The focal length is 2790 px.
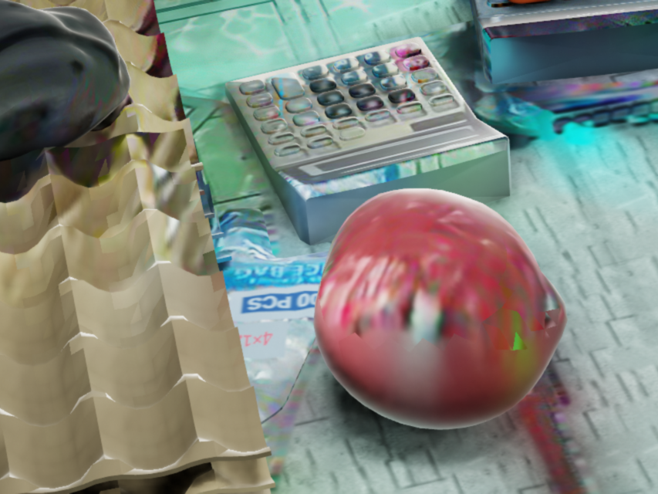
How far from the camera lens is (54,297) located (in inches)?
58.07

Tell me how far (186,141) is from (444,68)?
252 millimetres

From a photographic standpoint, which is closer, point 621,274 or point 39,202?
point 39,202

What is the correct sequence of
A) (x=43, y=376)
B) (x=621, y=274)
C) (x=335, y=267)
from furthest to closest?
(x=621, y=274), (x=335, y=267), (x=43, y=376)

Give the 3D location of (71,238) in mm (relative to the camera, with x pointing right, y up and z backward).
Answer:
(-140, 5, -1509)

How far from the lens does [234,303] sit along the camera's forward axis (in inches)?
65.30

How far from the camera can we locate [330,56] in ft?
6.15

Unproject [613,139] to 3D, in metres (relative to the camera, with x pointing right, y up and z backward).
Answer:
(0.181, 0.068, -1.772)

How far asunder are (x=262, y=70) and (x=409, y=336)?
1.382ft

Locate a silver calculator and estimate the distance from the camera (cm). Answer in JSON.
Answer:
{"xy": [334, 143], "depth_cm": 176.6}

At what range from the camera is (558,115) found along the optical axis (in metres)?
1.80

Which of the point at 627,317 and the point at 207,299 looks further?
the point at 627,317

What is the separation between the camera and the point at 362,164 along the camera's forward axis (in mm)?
1714

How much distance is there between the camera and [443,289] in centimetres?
149.7

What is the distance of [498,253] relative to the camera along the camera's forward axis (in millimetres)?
1519

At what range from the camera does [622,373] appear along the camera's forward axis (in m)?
1.59

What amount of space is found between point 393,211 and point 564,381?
0.14 meters

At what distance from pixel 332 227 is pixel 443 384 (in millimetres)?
243
